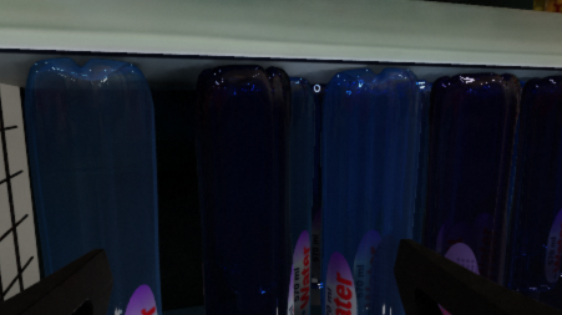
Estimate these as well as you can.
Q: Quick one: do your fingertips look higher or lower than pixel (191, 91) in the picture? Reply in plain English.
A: The fingertips are lower in the picture.
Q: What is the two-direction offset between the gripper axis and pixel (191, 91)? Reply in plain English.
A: Aligning the claw with pixel (191, 91) in the gripper frame takes 71 millimeters left and 51 millimeters down.
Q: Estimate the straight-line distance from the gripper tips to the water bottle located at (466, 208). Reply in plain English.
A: Distance is 210 millimeters.
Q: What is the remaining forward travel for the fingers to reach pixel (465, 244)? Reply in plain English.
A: Pixel (465, 244): 115 millimeters.
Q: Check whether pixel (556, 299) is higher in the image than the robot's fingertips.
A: No.
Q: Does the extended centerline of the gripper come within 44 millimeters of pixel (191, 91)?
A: no
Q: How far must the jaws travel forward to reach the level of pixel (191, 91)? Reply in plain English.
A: It's 349 millimeters.
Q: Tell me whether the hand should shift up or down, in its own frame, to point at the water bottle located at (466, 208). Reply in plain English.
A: The gripper should go down.
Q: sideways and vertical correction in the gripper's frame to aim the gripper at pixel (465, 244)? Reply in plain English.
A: Move the gripper 152 millimeters right and 95 millimeters down.
